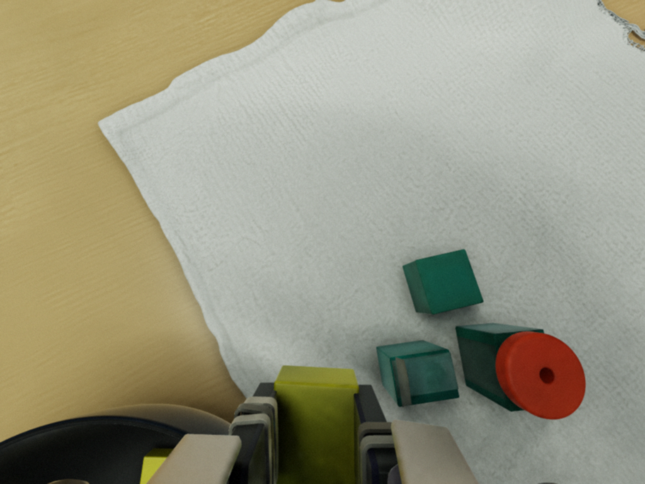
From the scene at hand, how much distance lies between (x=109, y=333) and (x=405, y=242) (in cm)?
20.4

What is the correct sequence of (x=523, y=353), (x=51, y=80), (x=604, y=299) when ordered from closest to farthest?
(x=523, y=353) < (x=604, y=299) < (x=51, y=80)

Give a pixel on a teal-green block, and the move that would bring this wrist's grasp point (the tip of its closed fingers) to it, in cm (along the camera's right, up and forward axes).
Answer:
(416,362), offset (4.9, -0.3, 4.4)

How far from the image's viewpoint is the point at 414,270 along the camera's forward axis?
0.504 ft

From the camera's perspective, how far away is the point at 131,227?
182 mm

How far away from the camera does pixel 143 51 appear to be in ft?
0.710

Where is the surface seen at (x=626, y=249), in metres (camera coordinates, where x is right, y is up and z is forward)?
(0.213, -0.005, 0.181)

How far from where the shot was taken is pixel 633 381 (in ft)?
0.531

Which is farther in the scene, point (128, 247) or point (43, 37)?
point (43, 37)

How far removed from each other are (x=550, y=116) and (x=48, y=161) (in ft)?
1.271

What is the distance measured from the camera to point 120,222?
0.183 meters

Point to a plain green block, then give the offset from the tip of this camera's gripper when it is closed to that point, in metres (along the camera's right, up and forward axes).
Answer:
(453, 275), offset (0.077, 0.039, 0.062)

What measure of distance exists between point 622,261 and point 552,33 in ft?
0.641

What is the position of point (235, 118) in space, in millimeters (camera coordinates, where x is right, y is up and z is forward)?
(-68, 96, 200)

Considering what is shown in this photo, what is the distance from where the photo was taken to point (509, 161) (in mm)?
195

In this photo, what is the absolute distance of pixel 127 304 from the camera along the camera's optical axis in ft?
0.560

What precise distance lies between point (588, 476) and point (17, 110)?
1.521 feet

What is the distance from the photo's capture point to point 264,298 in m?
0.170

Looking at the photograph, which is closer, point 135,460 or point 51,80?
point 135,460
